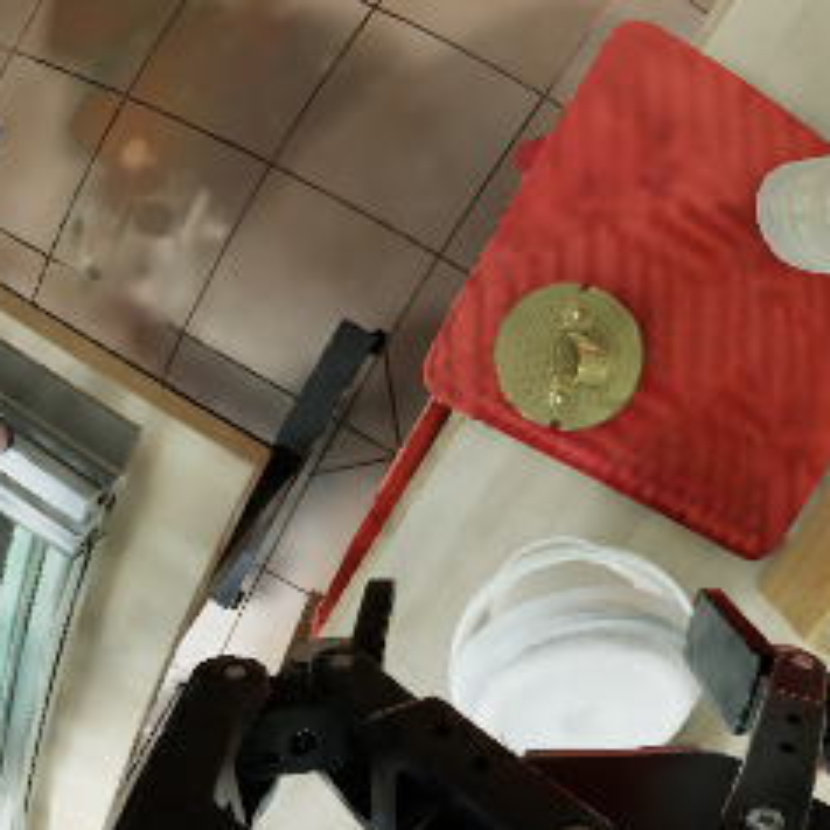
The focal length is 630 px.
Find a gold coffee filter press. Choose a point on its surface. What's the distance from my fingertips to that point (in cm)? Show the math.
Where the fingertips would meet: at (542, 604), depth ≈ 16.9 cm
Gold coffee filter press: at (597, 362), depth ≈ 20.9 cm
Ahead = object depth - fingertip depth = 20.9 - 16.9 = 4.0 cm
Right of the fingertips ≈ 2.4 cm
Down from the fingertips ≈ -7.6 cm
Total distance = √(ahead² + right² + down²) = √(4.0² + 2.4² + (-7.6)²) = 8.9 cm
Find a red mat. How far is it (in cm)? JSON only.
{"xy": [716, 334], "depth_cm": 23.9}
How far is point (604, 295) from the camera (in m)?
0.230
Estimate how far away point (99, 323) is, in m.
1.076
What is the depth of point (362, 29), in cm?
90.9
